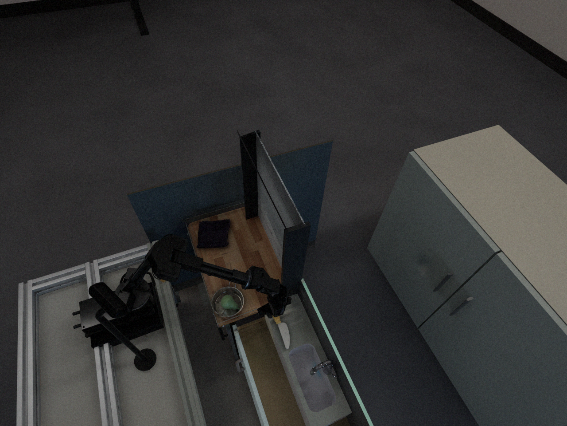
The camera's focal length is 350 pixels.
1. How much distance lies between the purple folded cloth near x=206, y=230 and point x=359, y=226, point to point in meters?
0.95 metres.
2. please estimate depth for the purple folded cloth near x=206, y=230
In meters, please.
1.22 metres.
3. Give me the difference in range between point x=25, y=203 and point x=544, y=416, the first being farther. In meters, please.
0.89 metres.
4. How far is point x=182, y=305 from point x=478, y=346 in meters?
1.19 metres.
5. Estimate depth: point x=182, y=305. In meters, please.
1.60 metres.
